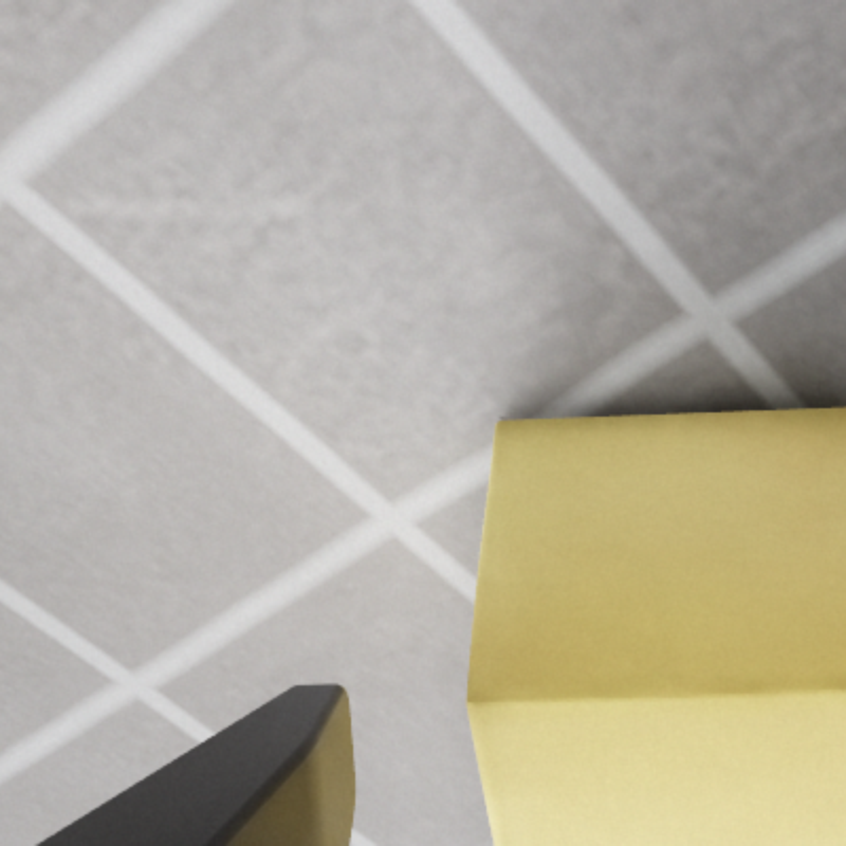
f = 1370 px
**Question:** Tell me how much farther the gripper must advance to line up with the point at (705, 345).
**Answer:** 2.4 centimetres

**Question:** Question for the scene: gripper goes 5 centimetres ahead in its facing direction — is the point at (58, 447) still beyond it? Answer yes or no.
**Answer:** No

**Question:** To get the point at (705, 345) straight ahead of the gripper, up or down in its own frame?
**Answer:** Up

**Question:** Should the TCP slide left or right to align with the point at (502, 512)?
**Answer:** Left

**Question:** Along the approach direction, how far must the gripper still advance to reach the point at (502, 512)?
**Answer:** 1.4 centimetres

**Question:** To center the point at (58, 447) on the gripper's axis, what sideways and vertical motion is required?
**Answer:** Left 6.0 centimetres; up 1.5 centimetres

